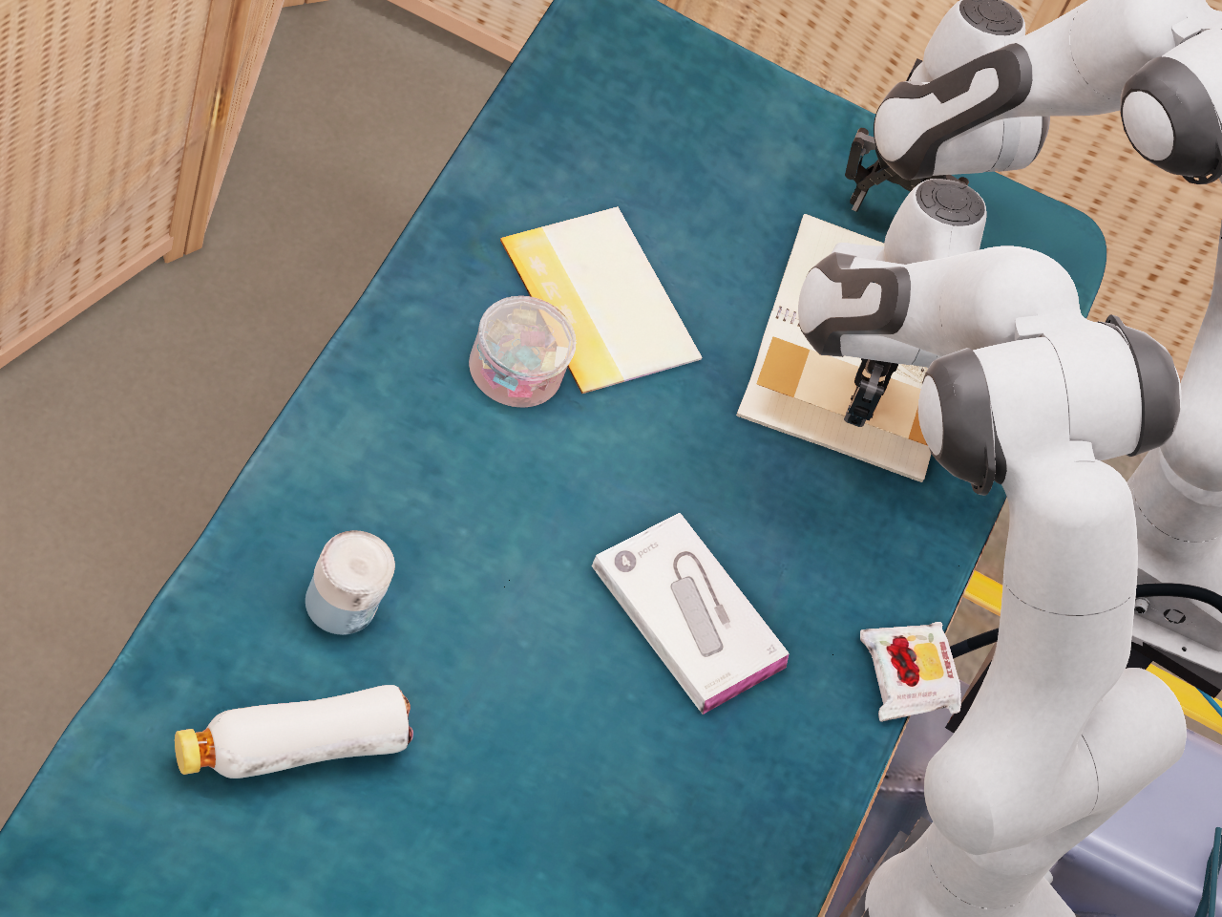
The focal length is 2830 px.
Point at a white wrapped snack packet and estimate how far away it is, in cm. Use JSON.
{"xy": [914, 666], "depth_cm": 287.6}
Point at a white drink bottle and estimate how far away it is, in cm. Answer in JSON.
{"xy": [229, 743], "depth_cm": 261.7}
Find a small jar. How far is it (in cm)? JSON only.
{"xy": [348, 622], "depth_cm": 275.1}
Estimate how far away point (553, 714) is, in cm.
278.1
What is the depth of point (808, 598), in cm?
292.4
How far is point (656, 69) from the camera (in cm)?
327.8
